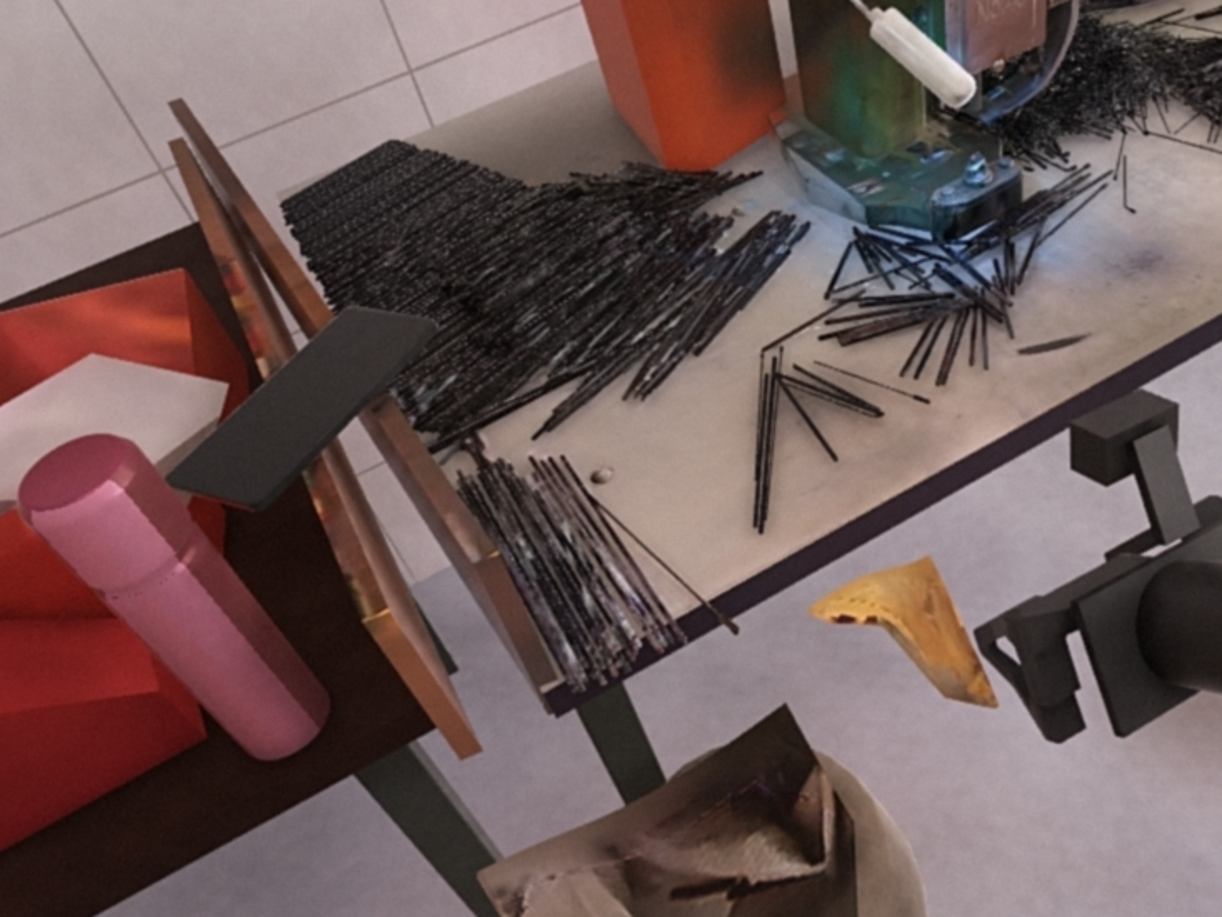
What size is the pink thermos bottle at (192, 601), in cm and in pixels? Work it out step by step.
Actual size ≈ 22.5 cm
Endpoints: (50, 451), (317, 733)
Size in the image = √((317 - 50)² + (733 - 451)²) = 388 px
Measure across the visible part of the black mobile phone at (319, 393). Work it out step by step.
Actual size ≈ 17.5 cm
Endpoints: (208, 498), (406, 313)
Size in the image = √((406 - 208)² + (498 - 313)²) = 271 px
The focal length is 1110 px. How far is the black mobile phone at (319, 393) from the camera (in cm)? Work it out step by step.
Depth = focal length × actual size / size in the image = 1110 × 17.5 / 271 = 71.7 cm
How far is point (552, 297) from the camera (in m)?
0.93
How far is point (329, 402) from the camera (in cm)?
70.1
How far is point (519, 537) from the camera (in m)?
0.75
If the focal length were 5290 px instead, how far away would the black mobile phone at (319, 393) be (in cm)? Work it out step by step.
Depth = focal length × actual size / size in the image = 5290 × 17.5 / 271 = 341.6 cm
